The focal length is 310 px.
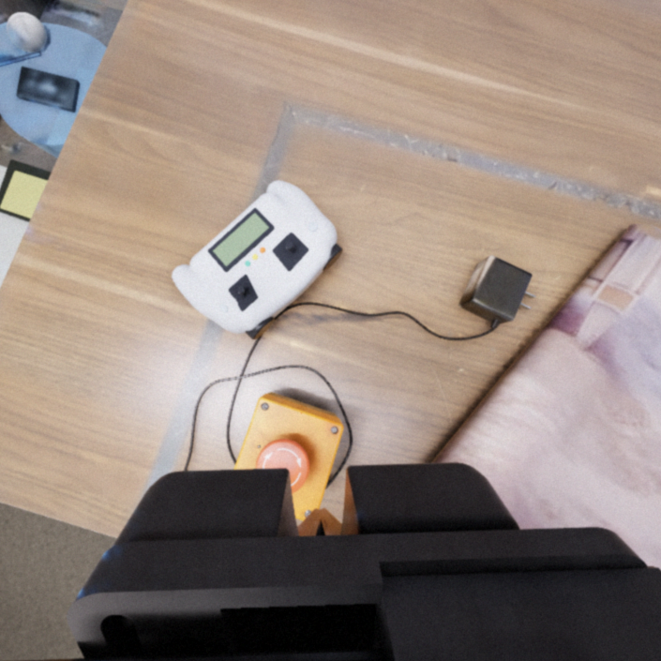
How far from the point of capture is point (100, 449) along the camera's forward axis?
28.4cm

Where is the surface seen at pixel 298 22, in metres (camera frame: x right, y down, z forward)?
(-0.037, -0.352, 0.355)

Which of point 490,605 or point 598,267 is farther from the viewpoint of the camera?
point 598,267

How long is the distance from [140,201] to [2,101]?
1.031 meters

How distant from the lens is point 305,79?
0.346 meters

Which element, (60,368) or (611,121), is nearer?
(60,368)

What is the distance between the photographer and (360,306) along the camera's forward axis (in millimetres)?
317

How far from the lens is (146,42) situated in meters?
0.341

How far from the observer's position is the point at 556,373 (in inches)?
11.14

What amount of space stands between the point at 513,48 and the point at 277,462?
508mm

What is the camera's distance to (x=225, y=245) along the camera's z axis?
0.900ft

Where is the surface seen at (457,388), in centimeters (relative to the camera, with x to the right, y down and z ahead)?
(12.6, 5.8, 31.2)

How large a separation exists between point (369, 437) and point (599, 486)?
20.1 centimetres

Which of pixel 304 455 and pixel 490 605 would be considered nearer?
pixel 490 605

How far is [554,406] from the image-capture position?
0.279 meters

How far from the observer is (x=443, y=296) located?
0.323 meters

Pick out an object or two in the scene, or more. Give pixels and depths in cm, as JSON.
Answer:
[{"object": "white controller", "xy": [253, 285], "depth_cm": 27.1}, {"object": "flat black box", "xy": [46, 89], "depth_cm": 84.1}, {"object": "white ball", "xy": [25, 33], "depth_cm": 81.8}]

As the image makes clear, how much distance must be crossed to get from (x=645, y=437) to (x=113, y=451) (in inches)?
19.17
